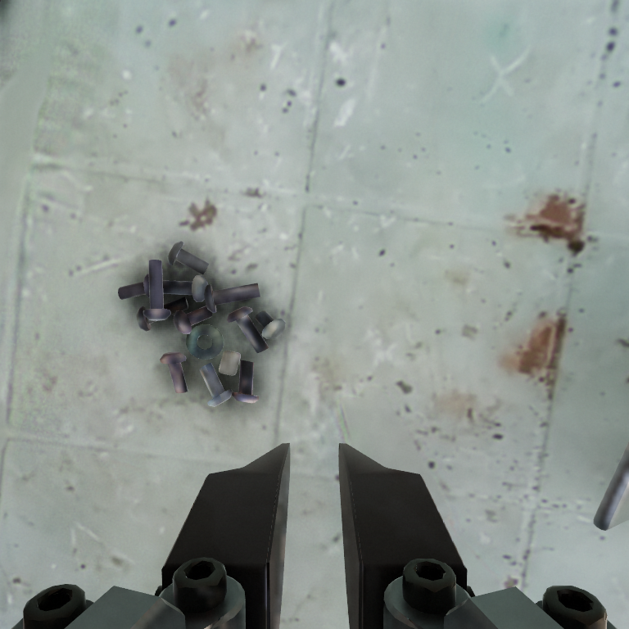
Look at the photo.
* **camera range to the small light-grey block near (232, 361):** 0.174 m
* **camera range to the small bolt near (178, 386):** 0.174 m
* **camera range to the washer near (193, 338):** 0.175 m
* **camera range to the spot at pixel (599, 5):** 0.170 m
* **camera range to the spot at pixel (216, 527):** 0.067 m
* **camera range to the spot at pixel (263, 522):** 0.069 m
